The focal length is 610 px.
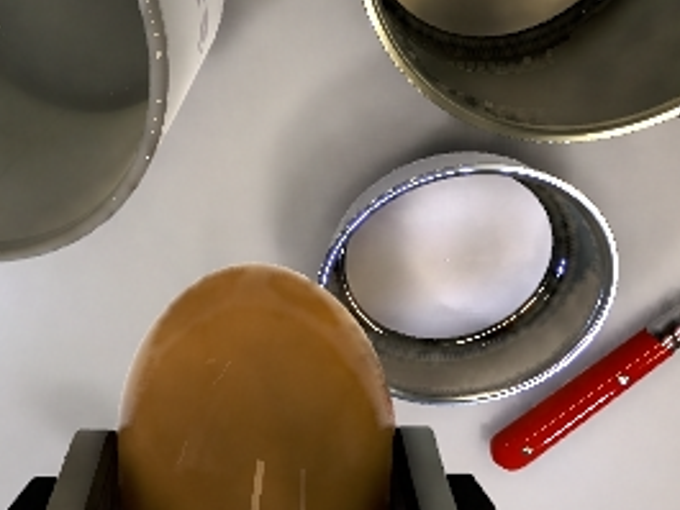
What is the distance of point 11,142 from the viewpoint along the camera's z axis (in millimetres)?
151

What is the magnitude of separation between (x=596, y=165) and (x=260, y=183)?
11.5cm

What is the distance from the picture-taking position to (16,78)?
0.175 meters

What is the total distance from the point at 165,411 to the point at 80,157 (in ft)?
0.317

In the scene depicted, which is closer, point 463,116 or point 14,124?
point 463,116

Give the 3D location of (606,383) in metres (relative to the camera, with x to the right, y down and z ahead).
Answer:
(0.104, 0.051, 0.256)

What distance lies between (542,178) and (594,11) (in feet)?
0.165

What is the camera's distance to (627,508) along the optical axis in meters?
0.318

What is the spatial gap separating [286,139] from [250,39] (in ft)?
0.114

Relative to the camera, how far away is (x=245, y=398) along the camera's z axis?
7.4cm

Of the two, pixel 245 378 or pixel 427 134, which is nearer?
pixel 245 378

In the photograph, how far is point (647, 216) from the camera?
0.755 ft

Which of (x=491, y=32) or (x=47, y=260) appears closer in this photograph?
(x=491, y=32)

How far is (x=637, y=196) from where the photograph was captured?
0.740 feet

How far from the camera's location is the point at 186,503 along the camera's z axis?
0.075m

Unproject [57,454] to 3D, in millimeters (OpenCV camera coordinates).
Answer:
(-137, 97, 279)

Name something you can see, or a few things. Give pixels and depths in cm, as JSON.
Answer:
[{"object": "small steel pan", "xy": [511, 265], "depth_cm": 23.6}, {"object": "brown egg", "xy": [304, 403], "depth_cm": 7.6}]

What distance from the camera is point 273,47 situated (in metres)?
0.188
